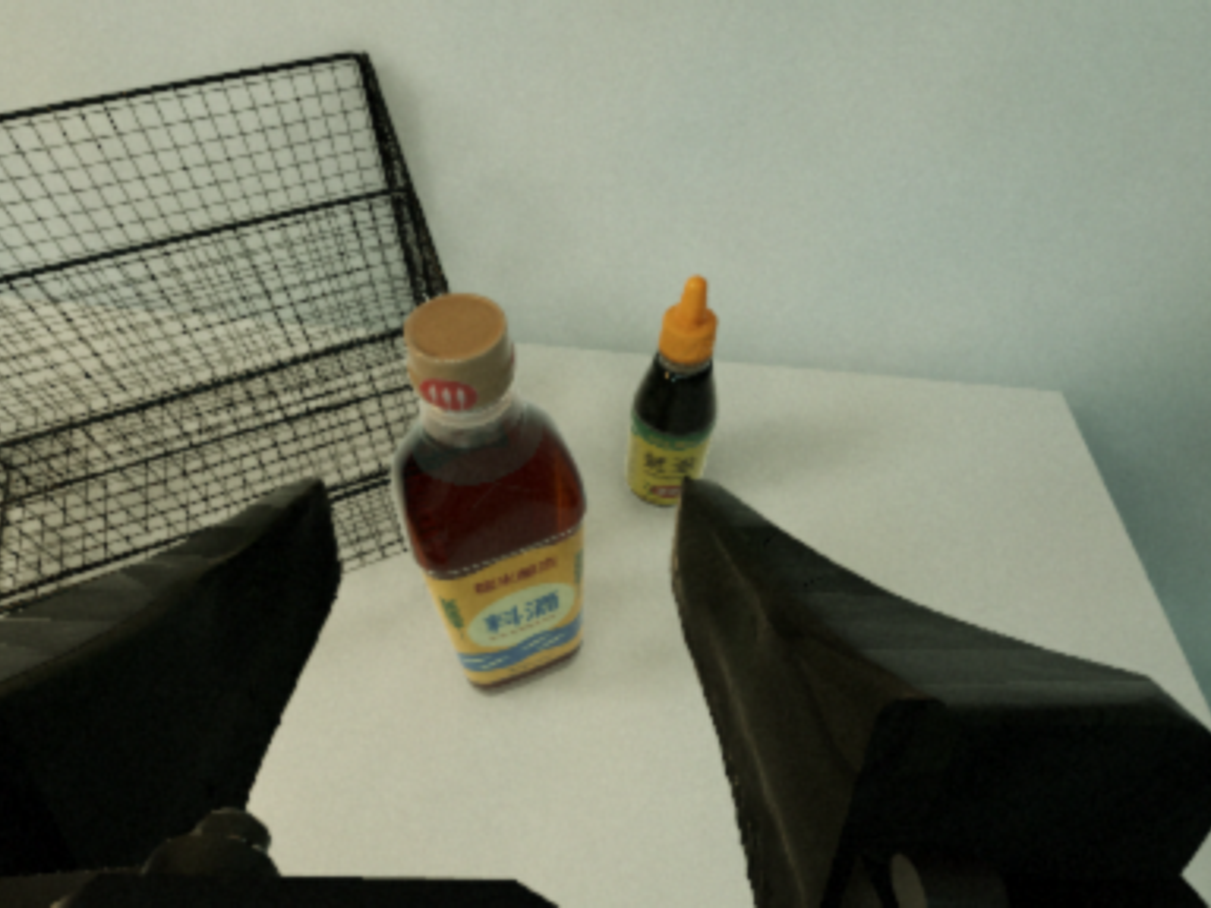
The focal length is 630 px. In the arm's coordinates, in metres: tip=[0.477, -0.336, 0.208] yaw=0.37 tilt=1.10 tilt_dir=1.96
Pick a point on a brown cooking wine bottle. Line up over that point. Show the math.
Brown cooking wine bottle: at (509, 531)
Where the gripper would land: (552, 795)
Error right in the image ~ -0.010 m
Error up in the image ~ 0.061 m
Image right, in the arm's axes = (cos(yaw), sin(yaw)) = (cos(0.37), sin(0.37)) = (0.932, 0.362)
Image up, in the arm's axes = (-sin(yaw), cos(yaw)) = (-0.362, 0.932)
Move = error right * image right + error up * image up = -0.010 * (0.932, 0.362) + 0.061 * (-0.362, 0.932) = (-0.031, 0.053) m
Goal = tip + move = (0.477, -0.336) + (-0.031, 0.053) = (0.446, -0.283) m
Distance to move = sqrt((-0.031)**2 + 0.053**2) = 0.061 m
Lined up before the move (within 0.02 m)? 0.061 >= 0.02, so no
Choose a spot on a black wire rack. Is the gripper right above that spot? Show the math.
Black wire rack: at (411, 206)
Where the gripper would land: (552, 795)
Error right in the image ~ -0.076 m
Error up in the image ~ 0.283 m
Image right, in the arm's axes = (cos(yaw), sin(yaw)) = (cos(0.37), sin(0.37)) = (0.932, 0.362)
Image up, in the arm's axes = (-sin(yaw), cos(yaw)) = (-0.362, 0.932)
Move = error right * image right + error up * image up = -0.076 * (0.932, 0.362) + 0.283 * (-0.362, 0.932) = (-0.173, 0.236) m
Goal = tip + move = (0.477, -0.336) + (-0.173, 0.236) = (0.304, -0.100) m
Distance to move = sqrt((-0.173)**2 + 0.236**2) = 0.293 m
Lined up (within 0.02 m)? 0.293 >= 0.02, so no
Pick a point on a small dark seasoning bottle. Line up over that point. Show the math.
Small dark seasoning bottle: at (685, 433)
Where the gripper would land: (552, 795)
Error right in the image ~ 0.086 m
Error up in the image ~ 0.182 m
Image right, in the arm's axes = (cos(yaw), sin(yaw)) = (cos(0.37), sin(0.37)) = (0.932, 0.362)
Image up, in the arm's axes = (-sin(yaw), cos(yaw)) = (-0.362, 0.932)
Move = error right * image right + error up * image up = 0.086 * (0.932, 0.362) + 0.182 * (-0.362, 0.932) = (0.014, 0.201) m
Goal = tip + move = (0.477, -0.336) + (0.014, 0.201) = (0.491, -0.135) m
Distance to move = sqrt(0.014**2 + 0.201**2) = 0.201 m
Lined up before the move (within 0.02 m)? 0.201 >= 0.02, so no
